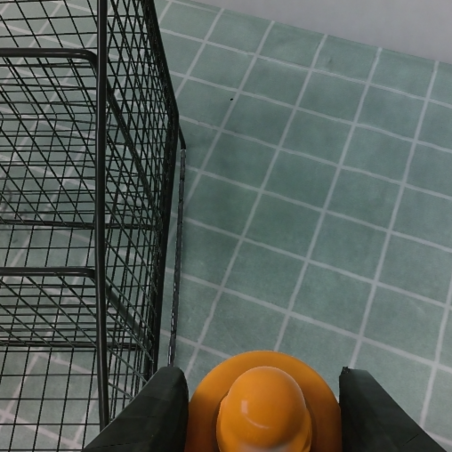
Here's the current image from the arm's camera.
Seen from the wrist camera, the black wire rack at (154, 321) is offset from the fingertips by 5.9 cm to the left.
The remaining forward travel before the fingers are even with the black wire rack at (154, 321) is 18.1 cm.
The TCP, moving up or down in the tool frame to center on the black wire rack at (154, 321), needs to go 7.3 cm down.
